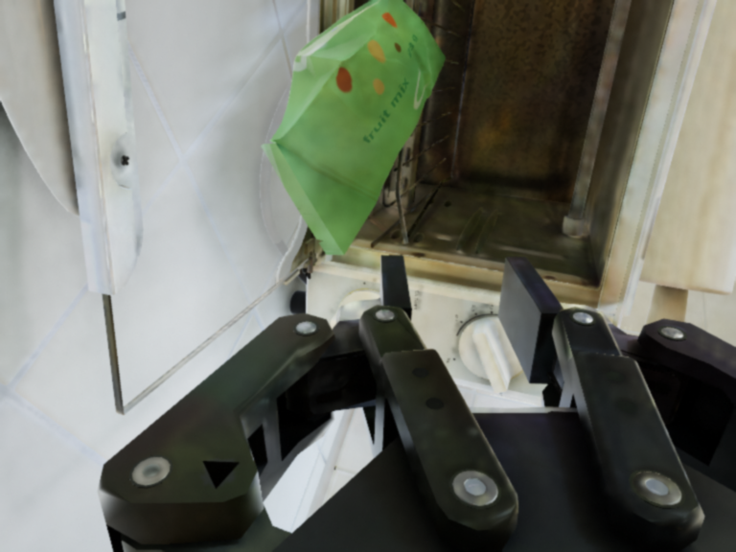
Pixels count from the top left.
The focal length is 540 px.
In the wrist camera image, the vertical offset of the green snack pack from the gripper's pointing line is 3 cm up.
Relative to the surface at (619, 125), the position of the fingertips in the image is lower.
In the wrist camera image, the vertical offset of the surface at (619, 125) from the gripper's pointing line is 2 cm up.
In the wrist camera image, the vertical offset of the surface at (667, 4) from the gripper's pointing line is 8 cm up.
